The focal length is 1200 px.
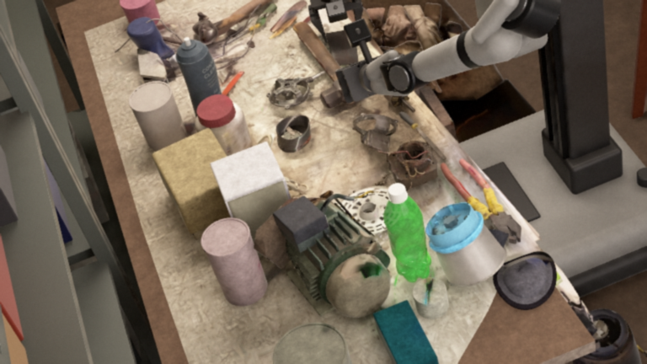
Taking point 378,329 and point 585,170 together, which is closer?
point 378,329

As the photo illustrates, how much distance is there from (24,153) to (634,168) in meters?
1.414

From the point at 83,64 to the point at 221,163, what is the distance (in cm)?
74.8

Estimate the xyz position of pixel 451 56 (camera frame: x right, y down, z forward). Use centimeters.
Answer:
(21.1, -20.8, 197.7)

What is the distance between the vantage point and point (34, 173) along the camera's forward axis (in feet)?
6.515

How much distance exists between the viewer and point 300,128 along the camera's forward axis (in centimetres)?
251.7

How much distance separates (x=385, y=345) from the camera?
2.058 meters

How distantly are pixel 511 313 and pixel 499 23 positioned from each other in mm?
522

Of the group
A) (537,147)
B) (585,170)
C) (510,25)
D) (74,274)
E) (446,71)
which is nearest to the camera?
(510,25)

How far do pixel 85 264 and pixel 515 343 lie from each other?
3.897 feet

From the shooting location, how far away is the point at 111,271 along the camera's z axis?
7.945 ft

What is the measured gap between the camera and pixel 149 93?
8.254 ft

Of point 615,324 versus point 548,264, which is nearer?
point 548,264

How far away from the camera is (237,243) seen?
6.963ft

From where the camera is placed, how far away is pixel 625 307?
2715 mm

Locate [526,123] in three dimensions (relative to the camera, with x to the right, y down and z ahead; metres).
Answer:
(0.496, -0.143, 2.913)

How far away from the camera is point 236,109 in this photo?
96.71 inches
